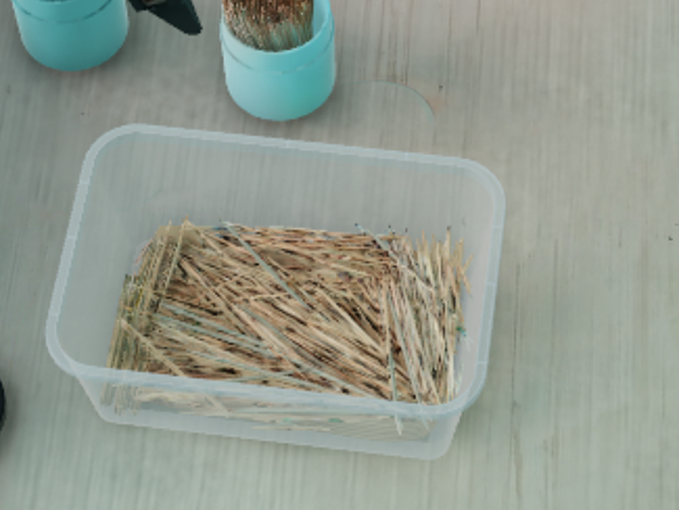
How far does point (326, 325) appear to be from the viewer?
928mm

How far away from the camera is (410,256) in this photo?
3.054ft

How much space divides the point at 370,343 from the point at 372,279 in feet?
0.10

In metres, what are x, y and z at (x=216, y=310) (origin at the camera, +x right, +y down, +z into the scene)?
(-0.053, 0.024, 0.937)

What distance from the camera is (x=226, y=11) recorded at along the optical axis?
0.96 meters

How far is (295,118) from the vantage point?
1.00 m

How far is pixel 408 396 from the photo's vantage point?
0.91 meters

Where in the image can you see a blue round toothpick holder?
(291, 72)

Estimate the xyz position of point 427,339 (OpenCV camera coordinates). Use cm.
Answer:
(3.7, 3.6, 92.2)

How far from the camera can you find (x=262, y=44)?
37.92 inches

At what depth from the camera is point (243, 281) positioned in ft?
3.09

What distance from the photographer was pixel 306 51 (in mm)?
962
